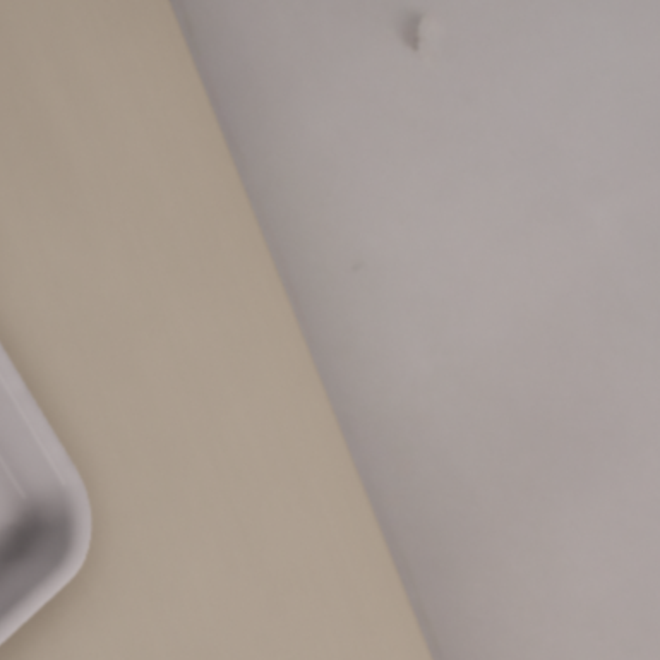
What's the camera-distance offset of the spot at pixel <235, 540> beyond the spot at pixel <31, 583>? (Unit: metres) Looks like 0.110 m.
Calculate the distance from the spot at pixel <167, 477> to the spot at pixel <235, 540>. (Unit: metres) My estimate is 0.042 m.
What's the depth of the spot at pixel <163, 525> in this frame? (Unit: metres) Approximately 0.375 m.
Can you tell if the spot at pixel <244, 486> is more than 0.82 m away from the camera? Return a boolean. false
